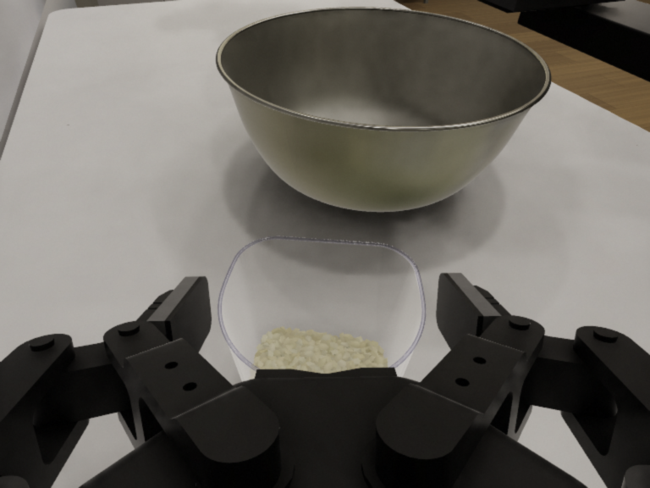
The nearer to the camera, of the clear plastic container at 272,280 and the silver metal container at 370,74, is the clear plastic container.
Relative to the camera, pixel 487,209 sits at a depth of 11.7 in.
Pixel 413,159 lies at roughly 8.4 in from the camera.
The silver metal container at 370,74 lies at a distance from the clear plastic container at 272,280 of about 10.8 in.
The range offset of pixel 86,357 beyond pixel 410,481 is 1.8 in.
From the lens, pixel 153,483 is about 2.4 in away.
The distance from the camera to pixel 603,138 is 14.8 in.
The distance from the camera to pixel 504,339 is 3.8 in.
